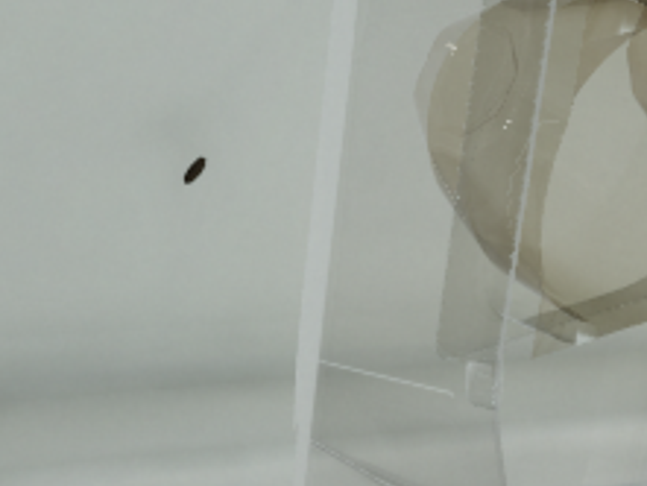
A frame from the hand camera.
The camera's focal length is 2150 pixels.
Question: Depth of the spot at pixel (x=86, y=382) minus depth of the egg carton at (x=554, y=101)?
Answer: 13.0 centimetres

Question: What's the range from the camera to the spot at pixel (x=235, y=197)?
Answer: 31.8 centimetres

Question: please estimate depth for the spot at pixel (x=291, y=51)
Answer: 31.4 centimetres

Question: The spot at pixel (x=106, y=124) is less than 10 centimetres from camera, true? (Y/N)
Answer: N

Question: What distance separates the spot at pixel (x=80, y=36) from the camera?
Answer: 28.8 centimetres

